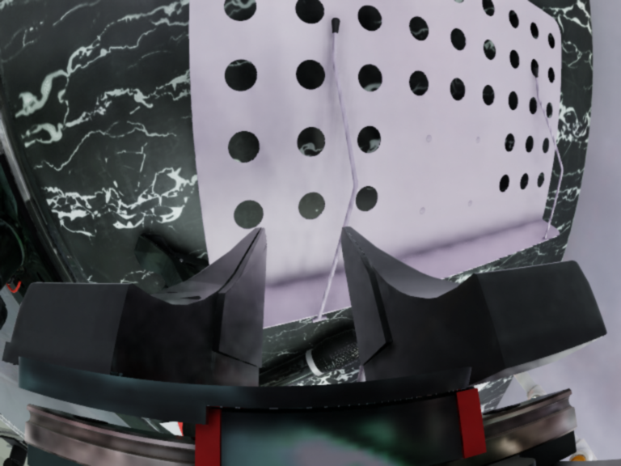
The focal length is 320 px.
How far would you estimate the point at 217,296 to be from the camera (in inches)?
2.92

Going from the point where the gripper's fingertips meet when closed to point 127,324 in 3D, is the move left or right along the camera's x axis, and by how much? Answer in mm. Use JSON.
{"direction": "left", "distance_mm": 20}

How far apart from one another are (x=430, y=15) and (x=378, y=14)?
61 mm

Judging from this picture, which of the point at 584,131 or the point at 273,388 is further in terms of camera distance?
the point at 584,131

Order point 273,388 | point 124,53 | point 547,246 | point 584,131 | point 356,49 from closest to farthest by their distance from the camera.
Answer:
point 273,388 → point 356,49 → point 124,53 → point 584,131 → point 547,246

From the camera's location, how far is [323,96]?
0.616 feet

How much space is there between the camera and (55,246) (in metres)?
0.289

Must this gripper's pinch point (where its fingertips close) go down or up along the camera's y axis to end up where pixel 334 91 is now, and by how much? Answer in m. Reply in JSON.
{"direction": "up", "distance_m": 0.086}

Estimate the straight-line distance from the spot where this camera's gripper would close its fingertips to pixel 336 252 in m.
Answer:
0.050

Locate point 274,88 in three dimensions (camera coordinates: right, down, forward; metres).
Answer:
(-0.021, -0.085, 0.175)

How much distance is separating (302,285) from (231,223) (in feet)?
0.225

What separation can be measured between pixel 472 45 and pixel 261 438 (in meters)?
0.294

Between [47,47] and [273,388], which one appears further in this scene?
[47,47]

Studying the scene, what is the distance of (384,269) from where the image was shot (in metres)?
0.092

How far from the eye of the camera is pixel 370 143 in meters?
0.294

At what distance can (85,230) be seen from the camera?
0.280 metres

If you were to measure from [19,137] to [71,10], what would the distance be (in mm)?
135

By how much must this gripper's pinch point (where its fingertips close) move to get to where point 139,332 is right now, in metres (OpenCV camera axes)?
(-0.020, 0.017, -0.107)

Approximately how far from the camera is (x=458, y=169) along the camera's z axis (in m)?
0.253

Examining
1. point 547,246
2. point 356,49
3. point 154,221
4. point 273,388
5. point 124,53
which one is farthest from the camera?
point 547,246

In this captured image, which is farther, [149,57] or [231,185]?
[149,57]

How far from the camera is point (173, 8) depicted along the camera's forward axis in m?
0.202

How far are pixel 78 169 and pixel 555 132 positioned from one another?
53.5cm

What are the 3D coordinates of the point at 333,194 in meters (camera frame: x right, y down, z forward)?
(0.016, -0.026, 0.216)

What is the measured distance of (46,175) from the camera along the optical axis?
0.243 m

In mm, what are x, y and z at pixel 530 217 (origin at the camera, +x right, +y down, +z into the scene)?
(274, -20, 331)

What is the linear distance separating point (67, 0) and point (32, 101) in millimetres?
101
